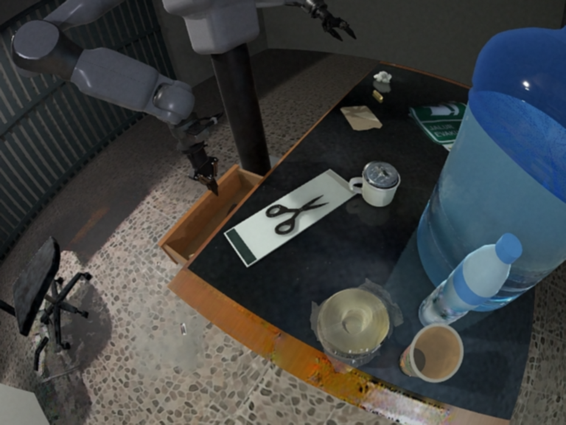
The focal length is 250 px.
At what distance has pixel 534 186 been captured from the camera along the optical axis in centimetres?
15.5

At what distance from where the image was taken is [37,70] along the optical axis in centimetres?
24.1

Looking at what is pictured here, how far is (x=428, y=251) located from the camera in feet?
1.206

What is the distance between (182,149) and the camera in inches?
22.55

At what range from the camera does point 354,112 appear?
2.522 ft

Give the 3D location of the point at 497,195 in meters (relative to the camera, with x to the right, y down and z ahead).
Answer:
(0.235, -0.018, 0.204)

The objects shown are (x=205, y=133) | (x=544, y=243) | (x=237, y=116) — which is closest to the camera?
(x=544, y=243)

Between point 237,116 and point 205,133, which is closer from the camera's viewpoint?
point 205,133

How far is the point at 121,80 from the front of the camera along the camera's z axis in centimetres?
37.2

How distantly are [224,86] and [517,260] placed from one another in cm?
88.2

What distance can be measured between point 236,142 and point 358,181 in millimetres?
614

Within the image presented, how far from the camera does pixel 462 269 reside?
0.239 metres

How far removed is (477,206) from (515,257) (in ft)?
0.278

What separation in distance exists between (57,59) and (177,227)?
0.513m

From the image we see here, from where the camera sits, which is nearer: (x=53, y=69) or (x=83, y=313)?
(x=53, y=69)

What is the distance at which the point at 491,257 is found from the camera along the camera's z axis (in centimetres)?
19.8

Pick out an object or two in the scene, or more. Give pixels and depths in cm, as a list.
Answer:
- white rectangular slab [250,235]: 50.6 cm
- flat tan sheet [357,119]: 73.8 cm
- drink cup [427,362]: 23.6 cm
- white mug [381,198]: 49.2 cm
- office chair [35,283]: 76.2 cm
- small water bottle [467,288]: 22.6 cm

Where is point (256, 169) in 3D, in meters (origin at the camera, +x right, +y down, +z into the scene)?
(-0.114, -0.183, 1.052)
